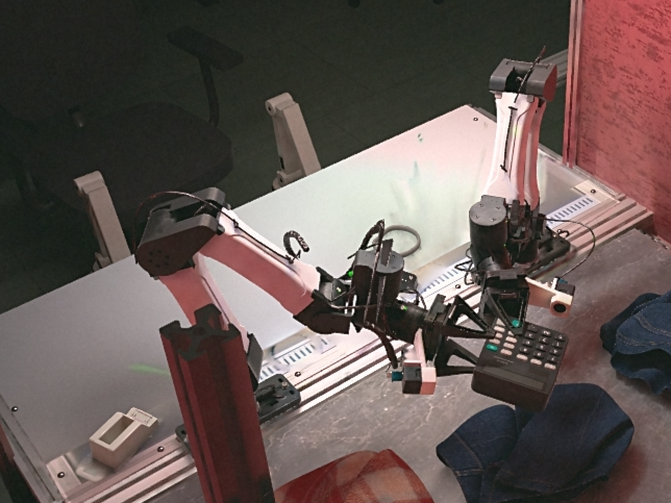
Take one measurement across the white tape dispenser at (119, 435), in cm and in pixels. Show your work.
Physical span ≈ 10.4 cm
Opposite edges: (97, 459), (144, 411)
Span in the image = sqrt((144 - 97)^2 + (459 - 411)^2) = 67 px
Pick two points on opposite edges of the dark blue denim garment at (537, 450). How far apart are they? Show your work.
Physical span ≈ 29.0 cm
Opposite edges: (456, 478), (631, 419)
Span in the image = sqrt((631 - 456)^2 + (478 - 419)^2) = 185 px
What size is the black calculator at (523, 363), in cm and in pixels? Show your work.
Physical span ≈ 11.5 cm
Opposite edges: (481, 350), (557, 375)
Span in the image = sqrt((557 - 481)^2 + (375 - 350)^2) = 80 px
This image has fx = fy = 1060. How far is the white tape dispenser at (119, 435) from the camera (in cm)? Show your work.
Depth = focal length * physical span / span in the image = 1060 * 10.4 / 67 = 164.5 cm
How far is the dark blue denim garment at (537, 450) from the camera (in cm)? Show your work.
Depth = focal length * physical span / span in the image = 1060 * 29.0 / 185 = 166.2 cm
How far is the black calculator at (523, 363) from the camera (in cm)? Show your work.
Depth = focal length * physical span / span in the image = 1060 * 11.5 / 80 = 152.4 cm
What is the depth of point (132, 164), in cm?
283.6
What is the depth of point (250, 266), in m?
1.485
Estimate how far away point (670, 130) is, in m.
1.981
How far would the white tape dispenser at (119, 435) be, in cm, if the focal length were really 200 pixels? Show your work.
Depth = focal length * physical span / span in the image = 200 * 10.4 / 67 = 31.0 cm
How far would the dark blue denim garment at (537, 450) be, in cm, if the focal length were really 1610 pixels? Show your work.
Depth = focal length * physical span / span in the image = 1610 * 29.0 / 185 = 252.4 cm
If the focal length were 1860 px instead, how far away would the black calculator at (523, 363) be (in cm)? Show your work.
Depth = focal length * physical span / span in the image = 1860 * 11.5 / 80 = 267.4 cm
